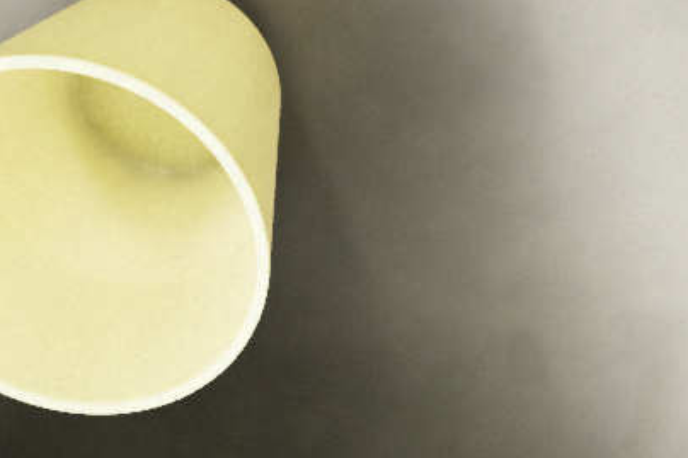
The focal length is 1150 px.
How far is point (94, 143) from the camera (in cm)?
29.4
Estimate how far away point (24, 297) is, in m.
0.250
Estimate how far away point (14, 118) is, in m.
0.264
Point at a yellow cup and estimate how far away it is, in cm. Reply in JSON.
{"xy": [75, 211], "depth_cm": 27.6}
